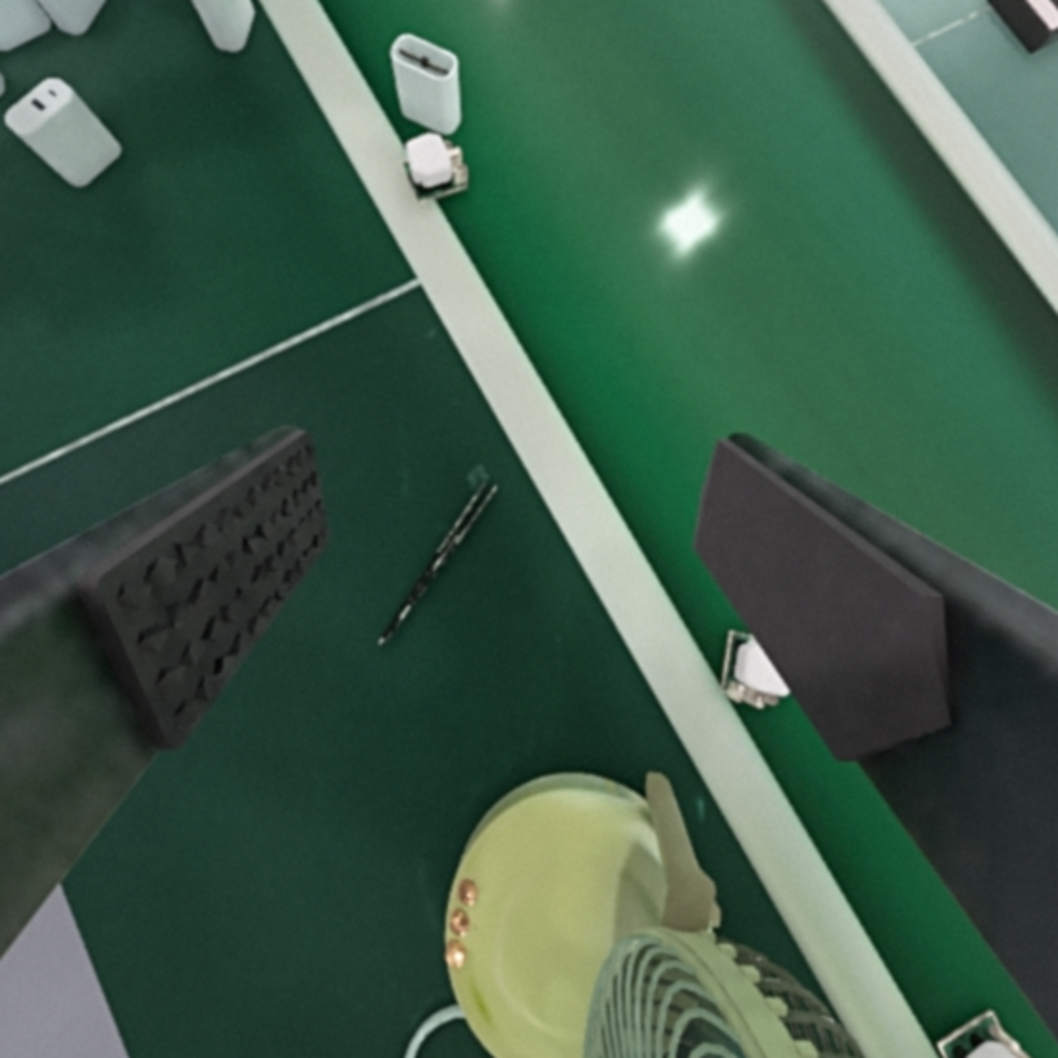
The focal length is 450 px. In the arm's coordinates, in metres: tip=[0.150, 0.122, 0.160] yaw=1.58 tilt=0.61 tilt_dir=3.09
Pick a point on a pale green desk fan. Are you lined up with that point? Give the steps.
Pale green desk fan: at (570, 887)
Spot straight below the gripper: (495, 549)
Offset right in the picture ≈ 0.046 m
Offset up in the picture ≈ -0.185 m
Picture right, in the arm's axes = (cos(yaw), sin(yaw)) = (cos(1.58), sin(1.58)) = (-0.009, 1.000)
Picture up, in the arm's axes = (-sin(yaw), cos(yaw)) = (-1.000, -0.009)
Move = offset right · picture right + offset up · picture up = 0.046 · (-0.009, 1.000) + (-0.185) · (-1.000, -0.009) = (0.185, 0.048) m
Target = tip + move = (0.150, 0.122) + (0.185, 0.048) = (0.335, 0.170) m
Distance to move = √(0.185² + 0.048²) = 0.191 m
Lined up (within 0.02 m)? 0.191 ≥ 0.02, so no
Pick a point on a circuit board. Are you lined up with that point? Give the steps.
Circuit board: at (426, 164)
Spot straight below the gripper: (495, 549)
Offset right in the picture ≈ -0.057 m
Offset up in the picture ≈ 0.278 m
Picture right, in the arm's axes = (cos(yaw), sin(yaw)) = (cos(1.58), sin(1.58)) = (-0.009, 1.000)
Picture up, in the arm's axes = (-sin(yaw), cos(yaw)) = (-1.000, -0.009)
Move = offset right · picture right + offset up · picture up = -0.057 · (-0.009, 1.000) + 0.278 · (-1.000, -0.009) = (-0.277, -0.060) m
Target = tip + move = (0.150, 0.122) + (-0.277, -0.060) = (-0.127, 0.062) m
Distance to move = √((-0.277)² + (-0.060)²) = 0.283 m
Lined up (within 0.02 m)? 0.283 ≥ 0.02, so no
